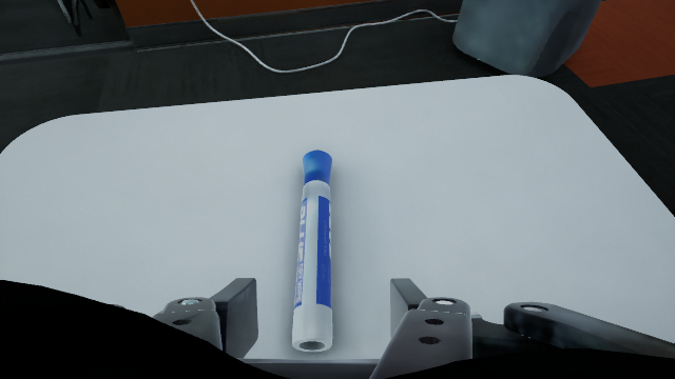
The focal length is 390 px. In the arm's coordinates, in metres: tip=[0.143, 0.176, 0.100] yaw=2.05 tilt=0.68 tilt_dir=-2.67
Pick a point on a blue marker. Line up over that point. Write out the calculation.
Blue marker: at (312, 212)
Where the gripper would land: (326, 353)
Gap right in the picture ≈ -0.008 m
Gap up in the picture ≈ 0.069 m
Picture right, in the arm's axes = (cos(yaw), sin(yaw)) = (cos(2.05), sin(2.05)) = (-0.461, 0.887)
Picture up, in the arm's axes = (-sin(yaw), cos(yaw)) = (-0.887, -0.461)
Move = gap right × picture right + gap up × picture up = -0.008 × (-0.461, 0.887) + 0.069 × (-0.887, -0.461) = (-0.058, -0.039) m
New position = tip + move = (0.143, 0.176) + (-0.058, -0.039) = (0.085, 0.137) m
Distance to move = √((-0.058)² + (-0.039)²) = 0.070 m
Lined up to begin with (within 0.02 m)? 0.070 ≥ 0.02, so no
